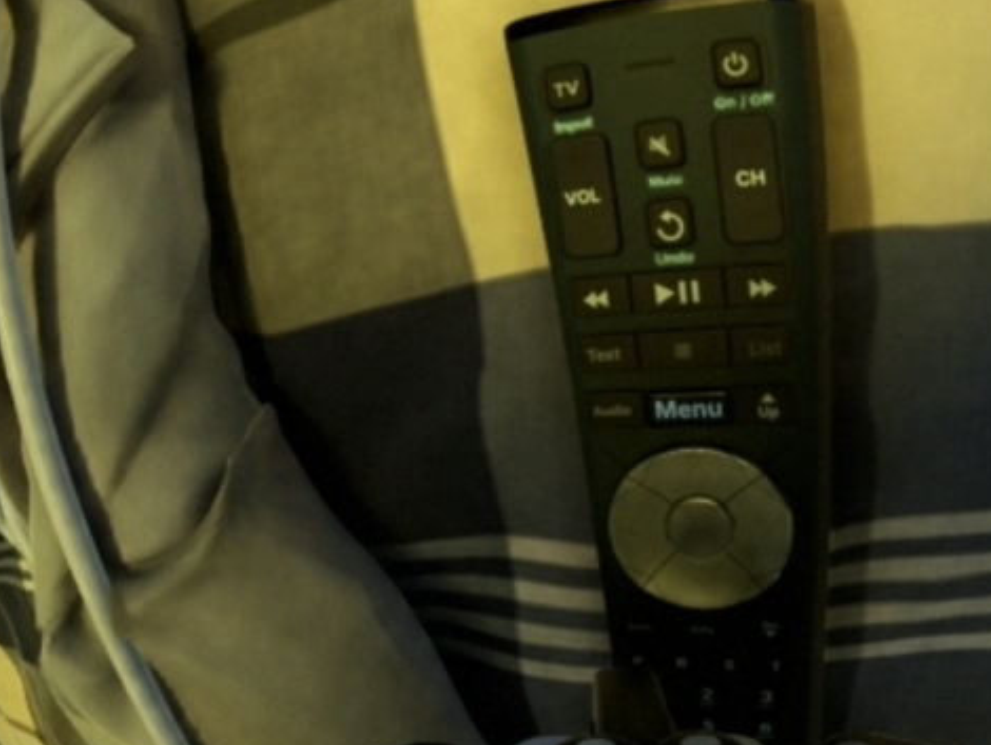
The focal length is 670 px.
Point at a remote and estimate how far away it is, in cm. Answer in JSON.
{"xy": [726, 604], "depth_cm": 12.2}
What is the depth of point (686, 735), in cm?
7.9
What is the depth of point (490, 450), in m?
0.14
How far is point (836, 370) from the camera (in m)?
0.12
